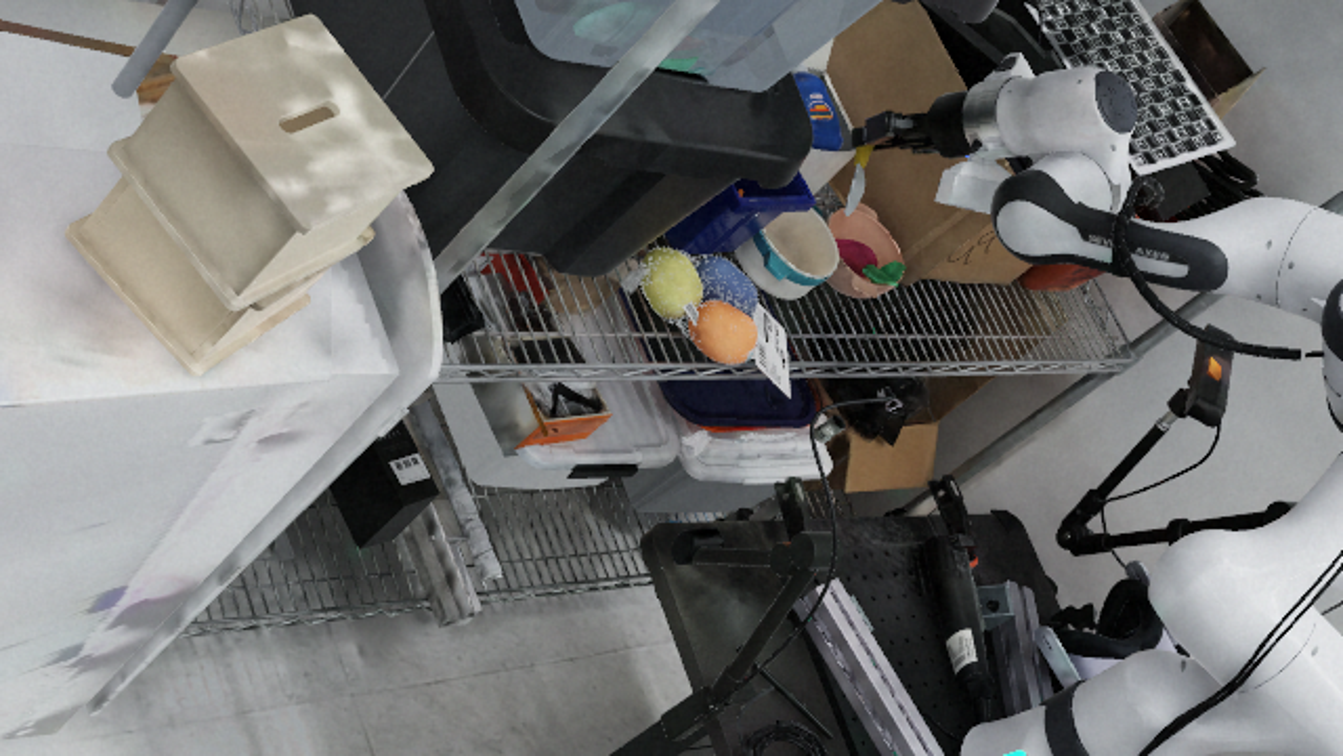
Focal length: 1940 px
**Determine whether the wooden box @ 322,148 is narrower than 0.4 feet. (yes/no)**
no

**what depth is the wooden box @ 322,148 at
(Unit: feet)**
4.9

